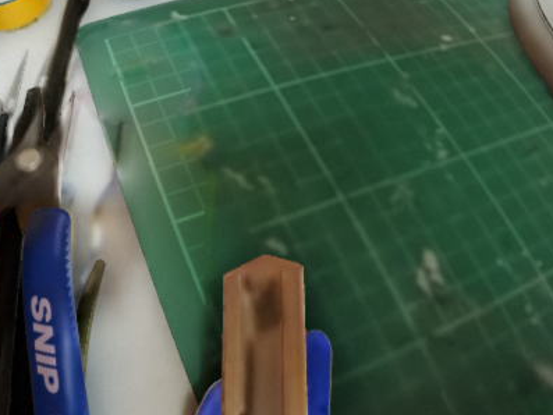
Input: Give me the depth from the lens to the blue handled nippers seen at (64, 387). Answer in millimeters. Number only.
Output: 115
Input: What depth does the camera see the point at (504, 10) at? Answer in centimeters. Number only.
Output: 22.7
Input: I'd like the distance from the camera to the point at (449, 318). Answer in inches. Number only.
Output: 5.7
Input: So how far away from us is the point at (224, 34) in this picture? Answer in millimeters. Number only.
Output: 198
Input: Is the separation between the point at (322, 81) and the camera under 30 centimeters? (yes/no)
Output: Yes
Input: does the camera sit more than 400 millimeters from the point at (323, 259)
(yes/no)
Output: No
